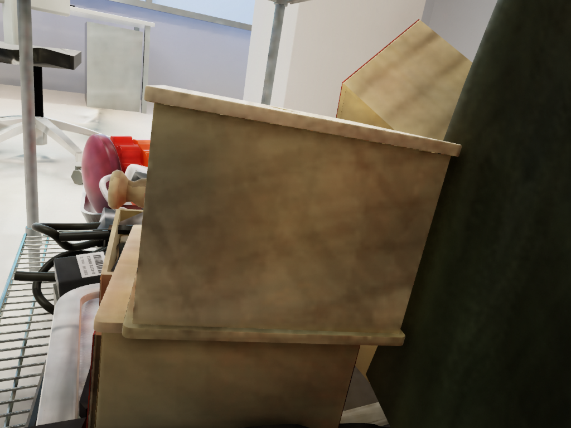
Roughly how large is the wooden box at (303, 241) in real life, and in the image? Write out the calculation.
True size ≈ 17.4 cm
Opposite edges: (108, 204), (419, 263)
Size in pixels = √((419 − 108)² + (263 − 204)²) = 317 px
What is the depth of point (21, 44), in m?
0.763
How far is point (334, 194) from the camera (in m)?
0.193
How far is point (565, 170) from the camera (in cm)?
14.7
